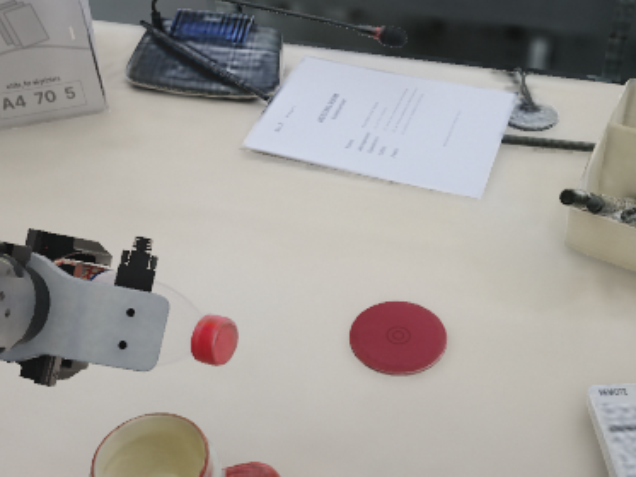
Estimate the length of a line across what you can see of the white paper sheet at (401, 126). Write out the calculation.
True size ≈ 29.0 cm
Edges: (269, 100), (499, 146)
Apparent size = √((499 - 269)² + (146 - 100)²) = 235 px
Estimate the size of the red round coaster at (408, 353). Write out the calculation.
True size ≈ 8.9 cm
Edges: (349, 339), (446, 339)
Apparent size = 446 - 349 = 97 px
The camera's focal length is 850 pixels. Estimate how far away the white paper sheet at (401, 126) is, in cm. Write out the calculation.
Depth = focal length × true size / apparent size = 850 × 29.0 / 235 = 104.9 cm
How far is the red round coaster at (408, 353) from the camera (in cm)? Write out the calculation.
Depth = focal length × true size / apparent size = 850 × 8.9 / 97 = 78.0 cm
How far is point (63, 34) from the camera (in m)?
1.019
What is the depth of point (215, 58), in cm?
112.6
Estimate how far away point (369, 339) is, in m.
0.774
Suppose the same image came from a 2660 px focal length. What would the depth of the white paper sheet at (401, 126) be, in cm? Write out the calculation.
Depth = focal length × true size / apparent size = 2660 × 29.0 / 235 = 328.3 cm
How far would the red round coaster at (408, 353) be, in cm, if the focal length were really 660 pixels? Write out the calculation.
Depth = focal length × true size / apparent size = 660 × 8.9 / 97 = 60.6 cm
